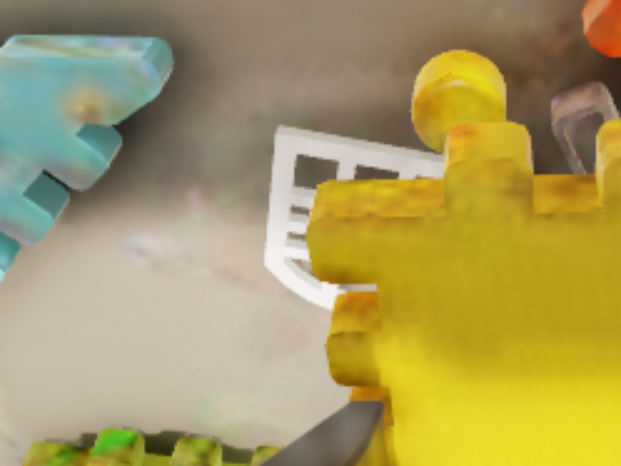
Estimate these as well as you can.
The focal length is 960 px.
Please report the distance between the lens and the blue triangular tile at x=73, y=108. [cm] 12.9 centimetres
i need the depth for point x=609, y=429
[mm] 98 millimetres
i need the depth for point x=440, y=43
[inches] 4.8 inches
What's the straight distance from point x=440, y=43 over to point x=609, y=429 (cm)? 5.3 centimetres
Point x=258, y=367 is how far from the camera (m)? 0.163 metres
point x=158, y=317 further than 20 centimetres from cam no
